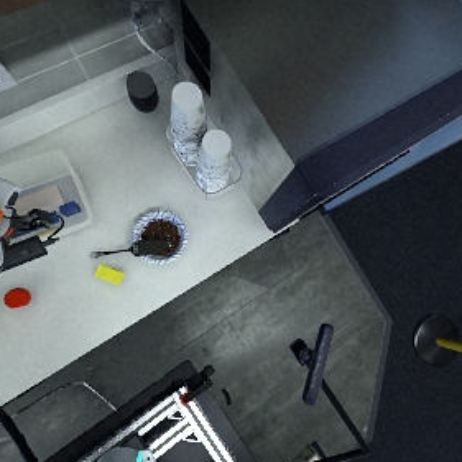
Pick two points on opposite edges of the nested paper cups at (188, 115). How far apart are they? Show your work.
True size: about 13.1 cm
Edges: (188, 82), (188, 138)
Apparent size = 138 - 82 = 56 px
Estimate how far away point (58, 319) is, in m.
0.91
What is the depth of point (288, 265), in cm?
198.9
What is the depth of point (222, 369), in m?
1.84
